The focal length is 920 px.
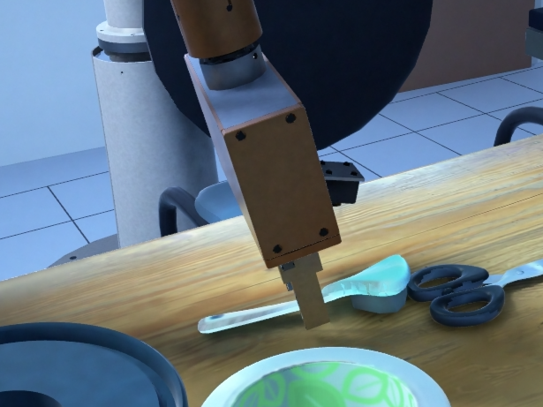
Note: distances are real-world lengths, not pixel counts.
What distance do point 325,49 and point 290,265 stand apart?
804 mm

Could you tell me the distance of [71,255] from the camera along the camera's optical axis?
1.688 m

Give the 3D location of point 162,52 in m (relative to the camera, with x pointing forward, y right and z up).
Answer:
(1.207, -0.142, 0.197)

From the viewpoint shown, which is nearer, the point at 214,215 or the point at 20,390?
the point at 20,390

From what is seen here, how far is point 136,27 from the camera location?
129.2cm

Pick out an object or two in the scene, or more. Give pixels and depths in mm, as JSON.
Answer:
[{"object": "black handled scissors", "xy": [452, 289], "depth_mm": 610}, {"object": "utensil", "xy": [372, 291], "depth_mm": 591}]

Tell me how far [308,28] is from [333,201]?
718mm

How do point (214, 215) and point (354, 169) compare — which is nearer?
point (354, 169)

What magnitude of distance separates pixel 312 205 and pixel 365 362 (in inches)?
4.37

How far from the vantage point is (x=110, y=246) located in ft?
5.606

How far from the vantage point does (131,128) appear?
132.6cm

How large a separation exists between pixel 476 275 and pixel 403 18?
2.454 ft

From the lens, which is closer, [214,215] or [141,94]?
[214,215]

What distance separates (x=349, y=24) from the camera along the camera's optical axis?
49.63 inches

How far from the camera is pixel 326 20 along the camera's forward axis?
49.03 inches

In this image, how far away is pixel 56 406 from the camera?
0.396m

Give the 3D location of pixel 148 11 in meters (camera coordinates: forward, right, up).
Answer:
(1.186, -0.157, 0.245)

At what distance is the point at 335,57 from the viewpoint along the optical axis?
127.4cm
